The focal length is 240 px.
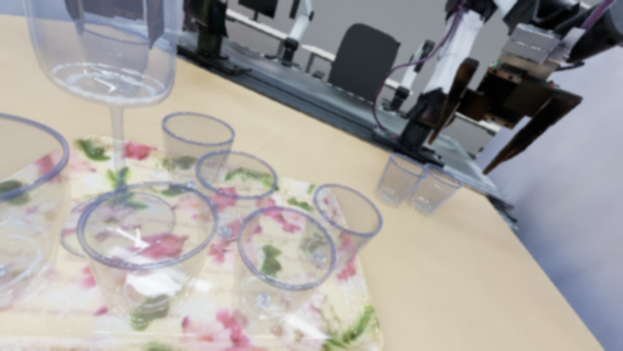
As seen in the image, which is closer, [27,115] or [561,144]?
[27,115]

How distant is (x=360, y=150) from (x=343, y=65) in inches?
65.22

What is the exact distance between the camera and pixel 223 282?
188 mm

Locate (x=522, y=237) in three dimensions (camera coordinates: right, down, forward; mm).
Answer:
(472, 138, 536)

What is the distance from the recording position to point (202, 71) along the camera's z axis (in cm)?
62.9

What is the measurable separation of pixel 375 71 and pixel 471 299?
6.534 feet

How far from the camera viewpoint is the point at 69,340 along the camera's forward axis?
0.129 metres

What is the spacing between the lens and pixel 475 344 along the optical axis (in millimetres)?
230

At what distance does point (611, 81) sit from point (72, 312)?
35.42 inches

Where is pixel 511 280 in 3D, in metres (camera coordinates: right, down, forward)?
(0.283, 0.149, 0.339)

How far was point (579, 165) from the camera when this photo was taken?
0.487 meters

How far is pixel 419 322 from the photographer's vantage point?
0.228 m

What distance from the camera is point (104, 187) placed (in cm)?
22.2

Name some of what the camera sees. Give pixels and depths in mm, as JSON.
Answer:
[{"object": "small clear cup", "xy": [149, 257], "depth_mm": 172}]

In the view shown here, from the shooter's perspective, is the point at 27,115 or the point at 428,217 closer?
the point at 27,115

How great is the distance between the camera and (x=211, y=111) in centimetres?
44.7

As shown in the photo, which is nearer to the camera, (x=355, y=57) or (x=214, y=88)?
(x=214, y=88)

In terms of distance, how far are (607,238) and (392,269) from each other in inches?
15.91
